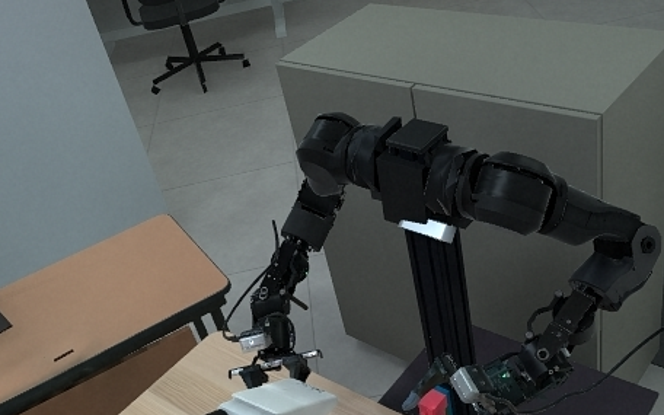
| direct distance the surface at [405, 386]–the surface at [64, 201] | 5.6 ft |
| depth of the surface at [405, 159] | 3.4 ft |
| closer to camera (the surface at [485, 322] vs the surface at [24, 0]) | the surface at [485, 322] |
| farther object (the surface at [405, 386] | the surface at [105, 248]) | the surface at [105, 248] |
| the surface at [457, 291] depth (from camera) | 3.9 ft |
